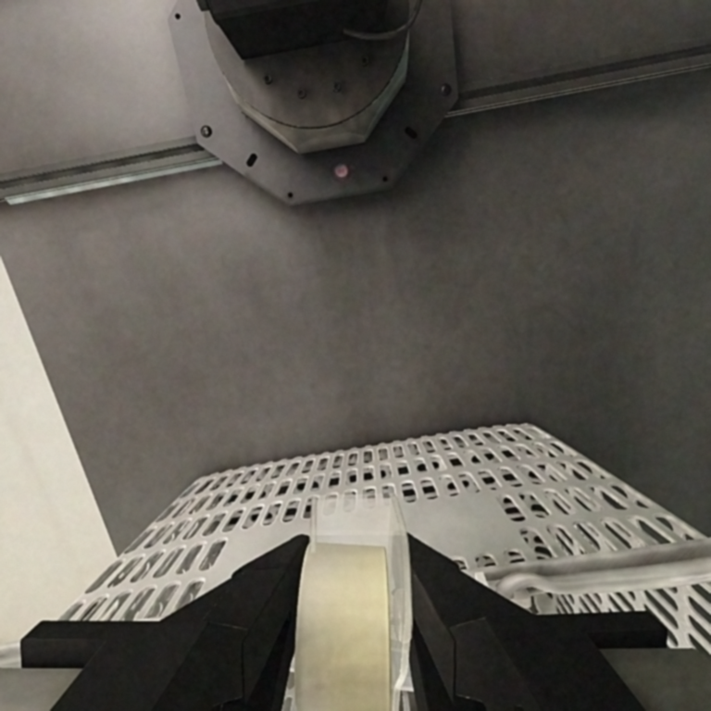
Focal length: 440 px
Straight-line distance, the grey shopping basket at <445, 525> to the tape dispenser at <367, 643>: 0.212 m.
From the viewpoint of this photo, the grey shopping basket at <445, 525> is 0.290 m away.
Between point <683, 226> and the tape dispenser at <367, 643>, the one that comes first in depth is the tape dispenser at <367, 643>.
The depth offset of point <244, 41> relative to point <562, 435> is -0.224 m.
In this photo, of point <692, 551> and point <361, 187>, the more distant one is point <361, 187>.
